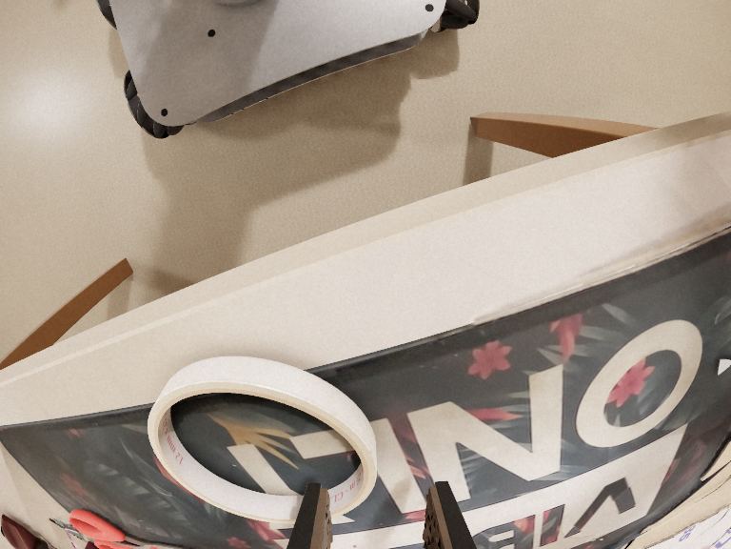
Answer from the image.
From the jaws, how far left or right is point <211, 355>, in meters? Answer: Something like 0.054 meters to the left.
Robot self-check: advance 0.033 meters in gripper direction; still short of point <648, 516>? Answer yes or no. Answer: yes
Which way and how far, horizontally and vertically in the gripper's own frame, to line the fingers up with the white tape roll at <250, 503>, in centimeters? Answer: You'd move 5.3 centimeters to the left and 2.5 centimeters down.
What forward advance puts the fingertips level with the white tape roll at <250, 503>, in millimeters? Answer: Roughly 30 millimeters ahead of the tips.
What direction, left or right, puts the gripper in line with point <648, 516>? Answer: I'd say right.
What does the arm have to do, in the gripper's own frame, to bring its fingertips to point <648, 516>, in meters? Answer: Measured from the fingertips in gripper coordinates, point <648, 516> lies 0.210 meters to the right, 0.113 meters down and 0.069 meters forward.
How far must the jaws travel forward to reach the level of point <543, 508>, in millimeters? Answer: About 48 millimeters, forward only.
